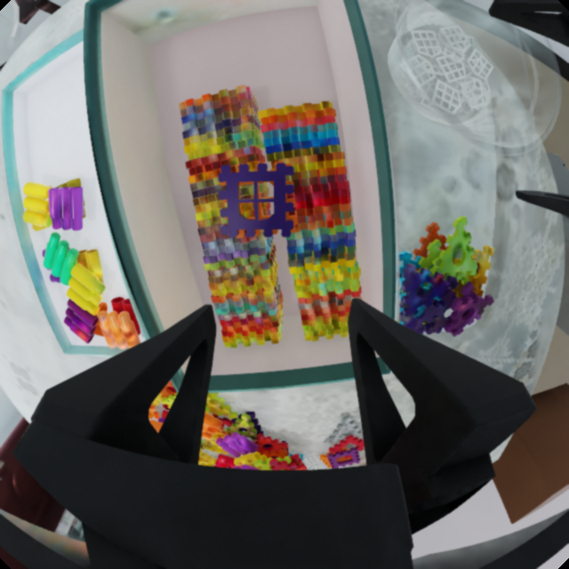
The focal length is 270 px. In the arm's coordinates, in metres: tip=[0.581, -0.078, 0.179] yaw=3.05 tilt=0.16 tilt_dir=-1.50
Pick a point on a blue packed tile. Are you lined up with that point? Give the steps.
Blue packed tile: pixel (303, 144)
Where the gripper would land: (286, 237)
Offset right in the picture ≈ 0.011 m
Offset up in the picture ≈ 0.074 m
Picture right, in the arm's axes = (cos(yaw), sin(yaw)) = (cos(3.05), sin(3.05)) = (-0.996, 0.091)
Picture up, in the arm's axes = (-sin(yaw), cos(yaw)) = (-0.091, -0.996)
Move = offset right · picture right + offset up · picture up = 0.011 · (-0.996, 0.091) + 0.074 · (-0.091, -0.996) = (-0.018, -0.073) m
Goal = tip + move = (0.581, -0.078) + (-0.018, -0.073) = (0.563, -0.151) m
Distance to move = √((-0.018)² + (-0.073)²) = 0.075 m
Lined up (within 0.02 m)? 0.075 ≥ 0.02, so no
